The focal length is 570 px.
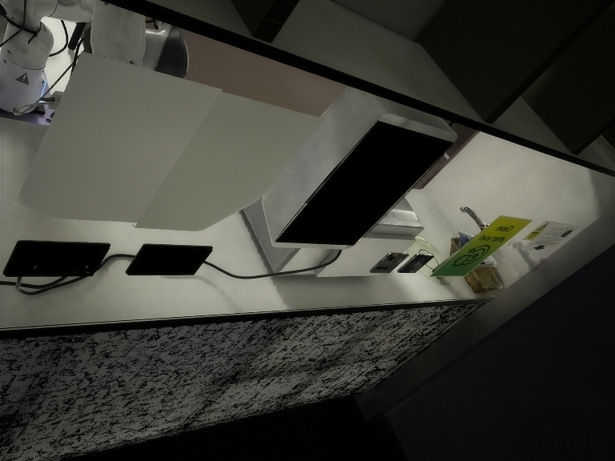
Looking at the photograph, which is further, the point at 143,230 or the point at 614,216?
the point at 614,216

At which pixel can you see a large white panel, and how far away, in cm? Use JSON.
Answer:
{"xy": [119, 169], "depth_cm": 81.7}

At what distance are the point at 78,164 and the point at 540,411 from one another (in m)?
2.090

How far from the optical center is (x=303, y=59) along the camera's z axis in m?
0.796

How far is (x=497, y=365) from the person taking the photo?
239.1 centimetres

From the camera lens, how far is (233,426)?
2.241 metres

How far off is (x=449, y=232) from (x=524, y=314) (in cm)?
44.3

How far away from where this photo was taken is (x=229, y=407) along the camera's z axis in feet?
6.375

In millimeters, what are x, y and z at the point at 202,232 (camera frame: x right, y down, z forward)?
(-274, 5, 1487)

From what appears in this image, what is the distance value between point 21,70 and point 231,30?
1016mm

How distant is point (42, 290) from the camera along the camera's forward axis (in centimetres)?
108.0

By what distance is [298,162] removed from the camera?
1130mm

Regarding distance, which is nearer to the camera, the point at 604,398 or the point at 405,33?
the point at 405,33

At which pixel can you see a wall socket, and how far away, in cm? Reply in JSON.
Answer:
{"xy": [174, 256], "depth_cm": 104.2}

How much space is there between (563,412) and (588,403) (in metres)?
0.105

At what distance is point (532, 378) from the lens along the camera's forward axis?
2.284 metres

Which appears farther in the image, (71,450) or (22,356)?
(71,450)

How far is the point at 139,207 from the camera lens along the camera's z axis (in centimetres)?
90.4

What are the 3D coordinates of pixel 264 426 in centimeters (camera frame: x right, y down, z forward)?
(-17.6, 80.4, 233.1)
